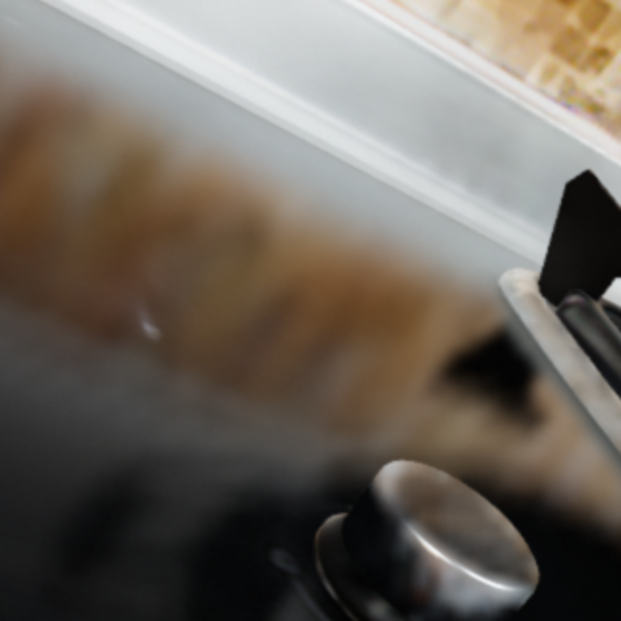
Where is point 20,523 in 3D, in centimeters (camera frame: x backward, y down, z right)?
(-22.9, 3.7, -5.1)

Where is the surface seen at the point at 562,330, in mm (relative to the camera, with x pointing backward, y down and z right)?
(-535, 8, 102)

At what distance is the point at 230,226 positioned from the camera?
432mm

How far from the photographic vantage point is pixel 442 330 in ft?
1.545

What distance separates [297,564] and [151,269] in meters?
0.118

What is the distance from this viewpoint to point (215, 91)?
1.889 ft

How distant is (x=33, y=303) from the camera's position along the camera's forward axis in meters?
0.304

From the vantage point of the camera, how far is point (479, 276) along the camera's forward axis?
1.867 feet

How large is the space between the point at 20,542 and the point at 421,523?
0.083 metres

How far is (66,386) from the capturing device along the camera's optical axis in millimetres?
280

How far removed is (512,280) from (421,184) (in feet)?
0.468

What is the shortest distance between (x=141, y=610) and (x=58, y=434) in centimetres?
4.8

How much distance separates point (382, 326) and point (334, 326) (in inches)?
1.25

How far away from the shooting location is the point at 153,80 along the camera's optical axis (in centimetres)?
53.0

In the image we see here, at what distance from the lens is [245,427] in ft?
1.027

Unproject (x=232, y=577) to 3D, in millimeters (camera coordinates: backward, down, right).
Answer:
(-254, 52, -15)

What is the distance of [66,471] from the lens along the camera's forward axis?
9.91 inches

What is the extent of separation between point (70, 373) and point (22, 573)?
2.93 inches
